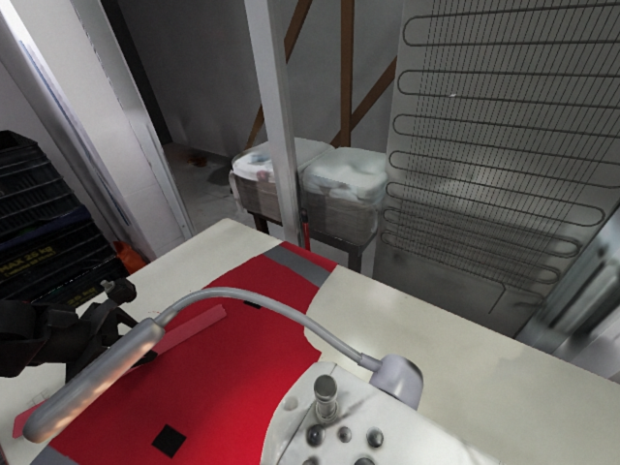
Input: Give me the range from the camera to the translucent pink strip seen at 180,332. Measure in cm. Leave out the unit.
Output: 49.1
Input: Find the distance between the grey machine lamp seen at 84,387 and the camera. Measure in cm. Leave out the unit.
Output: 18.3
Input: Find the distance between the orange plastic bag seen at 126,252 and the camera. Measure in cm. Leave out the unit.
Output: 141.5
Input: How far does the camera sit from the metallic grey pressure screw seen at 326,399? Measure in cm. Leave out the unit.
Output: 14.9
Input: I want to know how far the grey-brown box seen at 271,207 is from the camera. Measure in cm. Leave out the unit.
Output: 98.5
Input: between point 200,352 and point 31,282 which is further from camera
Output: point 31,282
Input: How much more depth does point 16,239 have than point 104,377? Measure in cm. Leave out the unit.
Output: 92.5
Input: Find the distance between point 77,260 and the camera. Measure in cm. Leave out the unit.
Output: 130.0
